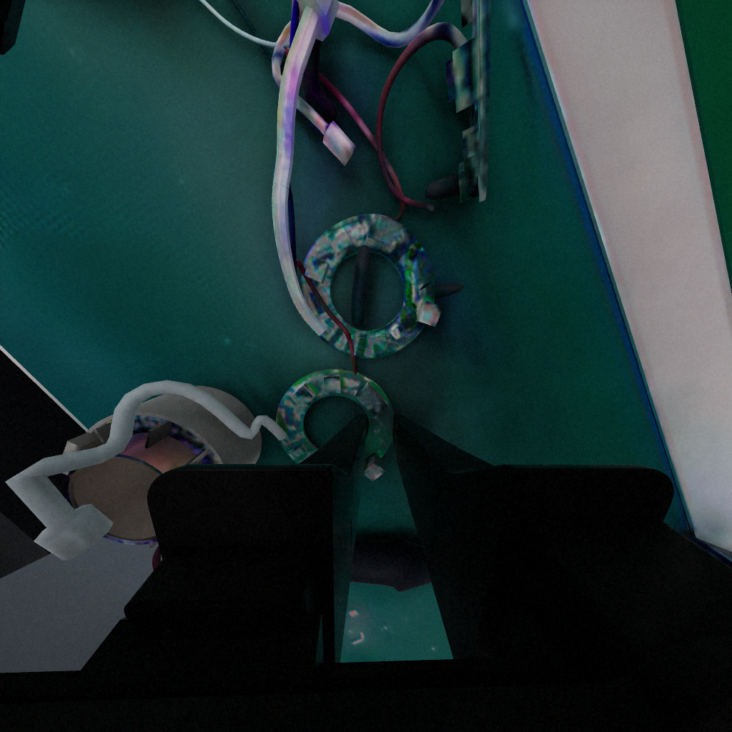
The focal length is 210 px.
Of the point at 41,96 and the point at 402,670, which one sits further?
the point at 41,96

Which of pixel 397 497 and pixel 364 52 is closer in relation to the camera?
pixel 364 52

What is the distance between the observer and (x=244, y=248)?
89 mm

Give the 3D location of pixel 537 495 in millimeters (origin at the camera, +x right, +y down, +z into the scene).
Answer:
(28, 21, 35)

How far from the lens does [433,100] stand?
7.9 centimetres

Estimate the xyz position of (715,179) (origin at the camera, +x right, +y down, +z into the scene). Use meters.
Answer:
(0.150, -0.080, 0.091)

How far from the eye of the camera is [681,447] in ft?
0.372

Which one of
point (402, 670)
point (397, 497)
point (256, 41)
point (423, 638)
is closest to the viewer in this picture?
point (402, 670)

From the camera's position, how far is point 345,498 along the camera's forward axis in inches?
1.86

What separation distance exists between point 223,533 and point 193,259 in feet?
0.341

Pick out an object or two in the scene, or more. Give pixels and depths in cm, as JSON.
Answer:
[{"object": "ring circuit board", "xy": [468, 182], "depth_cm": 6.8}]

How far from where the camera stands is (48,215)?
85 millimetres

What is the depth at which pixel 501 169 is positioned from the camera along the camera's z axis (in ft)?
0.276

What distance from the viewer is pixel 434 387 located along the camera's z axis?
105 millimetres

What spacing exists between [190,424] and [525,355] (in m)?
0.145

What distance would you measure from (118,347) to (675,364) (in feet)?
0.866

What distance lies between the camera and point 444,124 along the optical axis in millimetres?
80
